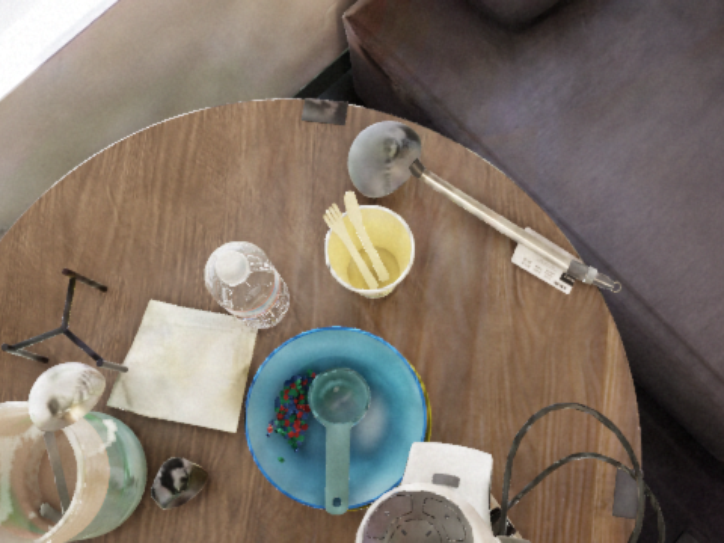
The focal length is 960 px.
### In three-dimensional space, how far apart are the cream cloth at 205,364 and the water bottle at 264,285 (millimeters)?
Somewhere around 178 mm.

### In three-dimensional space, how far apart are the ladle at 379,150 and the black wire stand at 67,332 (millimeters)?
Somewhere around 368 mm.

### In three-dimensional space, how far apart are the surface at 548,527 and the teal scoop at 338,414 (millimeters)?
Somewhere around 246 mm.

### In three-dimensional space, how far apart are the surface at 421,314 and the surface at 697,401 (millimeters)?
Somewhere around 911 mm.

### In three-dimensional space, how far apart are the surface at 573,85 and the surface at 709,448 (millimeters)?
Somewhere around 786 mm.

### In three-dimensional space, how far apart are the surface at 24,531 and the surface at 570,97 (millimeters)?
Somewhere around 1225 mm.

